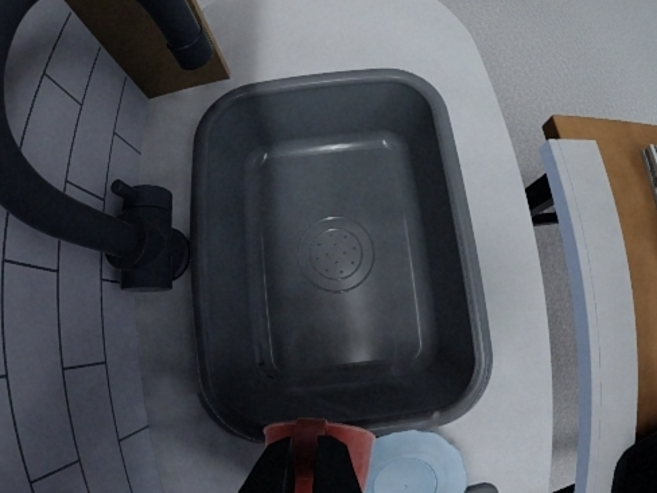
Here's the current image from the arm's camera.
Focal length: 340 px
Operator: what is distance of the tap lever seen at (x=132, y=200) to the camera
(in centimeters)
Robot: Depth: 17.0 centimeters.
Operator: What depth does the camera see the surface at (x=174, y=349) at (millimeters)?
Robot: I'd estimate 199 millimeters.
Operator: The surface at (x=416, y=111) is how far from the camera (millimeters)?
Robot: About 235 millimeters from the camera.
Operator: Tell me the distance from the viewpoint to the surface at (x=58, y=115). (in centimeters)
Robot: Roughly 13.5 centimeters from the viewpoint.
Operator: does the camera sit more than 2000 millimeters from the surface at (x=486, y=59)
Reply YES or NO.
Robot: NO.
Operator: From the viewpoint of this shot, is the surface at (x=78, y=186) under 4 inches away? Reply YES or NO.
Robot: NO.
